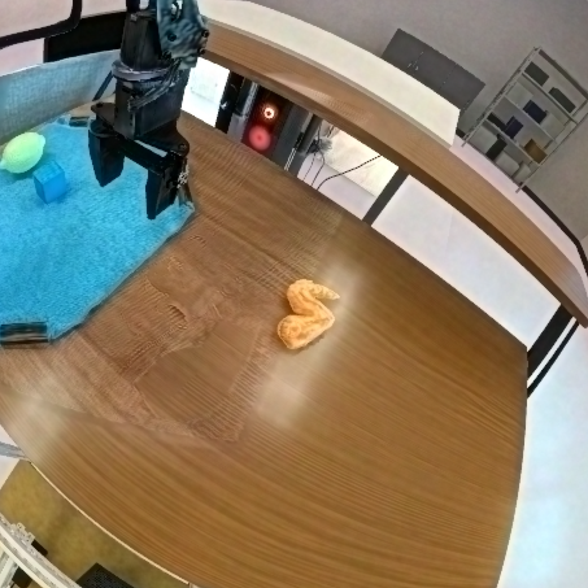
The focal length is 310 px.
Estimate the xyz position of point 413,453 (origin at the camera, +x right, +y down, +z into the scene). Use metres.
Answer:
(0.105, 0.148, 0.246)

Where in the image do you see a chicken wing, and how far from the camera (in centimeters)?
(303, 329), 26.3 centimeters

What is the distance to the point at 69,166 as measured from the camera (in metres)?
0.284

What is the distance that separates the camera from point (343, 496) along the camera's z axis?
209mm

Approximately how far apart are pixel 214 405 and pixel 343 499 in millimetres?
124

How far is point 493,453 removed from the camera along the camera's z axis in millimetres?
268

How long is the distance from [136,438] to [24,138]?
0.333m

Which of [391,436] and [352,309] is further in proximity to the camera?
[352,309]

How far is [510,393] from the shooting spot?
0.325 meters

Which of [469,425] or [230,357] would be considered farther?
[469,425]

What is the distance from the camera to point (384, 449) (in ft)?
0.793

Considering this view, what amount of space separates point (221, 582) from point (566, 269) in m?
0.518

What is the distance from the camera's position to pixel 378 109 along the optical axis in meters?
0.337

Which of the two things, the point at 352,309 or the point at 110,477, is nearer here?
the point at 110,477

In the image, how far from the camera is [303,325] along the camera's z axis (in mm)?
268

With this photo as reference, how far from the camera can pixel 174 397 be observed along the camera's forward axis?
0.214 meters

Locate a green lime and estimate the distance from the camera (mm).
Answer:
[25,157], 236 mm

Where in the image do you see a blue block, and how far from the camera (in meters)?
(53, 178), 0.237 meters

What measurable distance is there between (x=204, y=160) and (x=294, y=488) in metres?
0.369

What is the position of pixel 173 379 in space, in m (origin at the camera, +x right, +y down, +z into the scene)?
(-0.093, 0.065, 0.221)
